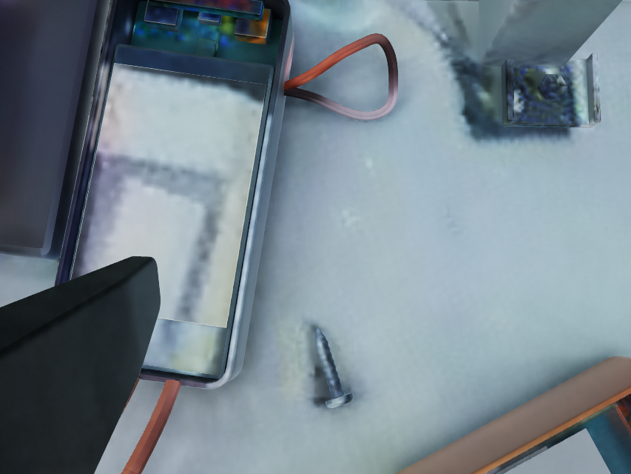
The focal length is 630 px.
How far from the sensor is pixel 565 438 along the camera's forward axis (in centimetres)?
20.2

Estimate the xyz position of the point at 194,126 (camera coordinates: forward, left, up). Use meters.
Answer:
(0.235, 0.045, 0.041)

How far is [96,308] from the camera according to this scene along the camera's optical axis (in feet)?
0.296

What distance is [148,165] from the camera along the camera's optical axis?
0.765 ft

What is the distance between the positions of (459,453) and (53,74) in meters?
0.213

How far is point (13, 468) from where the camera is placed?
0.075 m

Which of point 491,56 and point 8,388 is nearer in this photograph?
point 8,388

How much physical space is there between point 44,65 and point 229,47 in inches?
2.92

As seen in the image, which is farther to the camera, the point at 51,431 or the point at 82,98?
the point at 82,98

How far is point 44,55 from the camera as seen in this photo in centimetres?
25.6

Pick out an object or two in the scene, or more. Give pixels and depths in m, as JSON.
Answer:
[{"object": "small screw", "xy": [324, 354], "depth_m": 0.245}]

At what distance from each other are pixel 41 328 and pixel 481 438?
0.187m

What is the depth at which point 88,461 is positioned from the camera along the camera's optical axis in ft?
0.301

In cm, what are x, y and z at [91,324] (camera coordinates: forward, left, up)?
(8.9, 3.1, -1.2)

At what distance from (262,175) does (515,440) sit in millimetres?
126

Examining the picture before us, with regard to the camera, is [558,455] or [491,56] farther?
[491,56]

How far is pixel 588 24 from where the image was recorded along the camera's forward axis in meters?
0.226

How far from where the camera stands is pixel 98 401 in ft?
0.305
